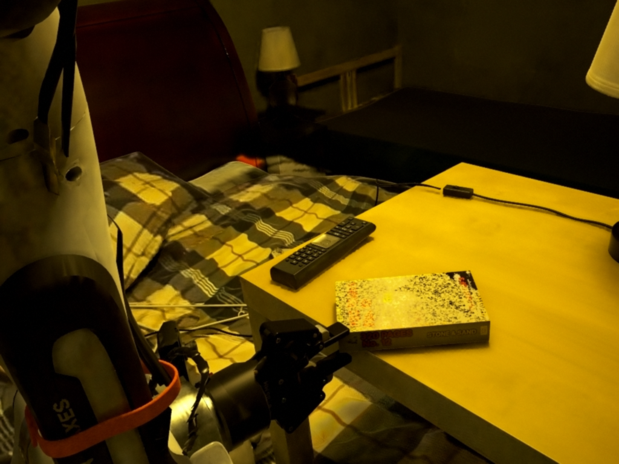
For this image, determine the depth of the lamp power cord at pixel (455, 191). Report lengths in inches. Leave out the unit. Answer: 38.1
How much distance separates the camera from the remote at pixel (346, 231), in inches? Leave out the unit. Answer: 33.2
Given 55 in, is the spot at pixel (540, 247) nearer the camera than that? Yes or no? Answer: Yes
So which is further, the book at pixel (412, 302) or the spot at pixel (188, 106)? Answer: spot at pixel (188, 106)
What's the as-the-crow-flies distance from the remote at pixel (346, 231) to the lamp power cord at pixel (455, 191), in inches? Leave out the unit. Answer: 9.6
how far the spot at pixel (15, 306) from the spot at pixel (188, 106)
Report lengths in inches. Leave out the unit. Answer: 84.1
Which one's further back, the spot at pixel (277, 194) or the spot at pixel (549, 368)? Answer: spot at pixel (277, 194)
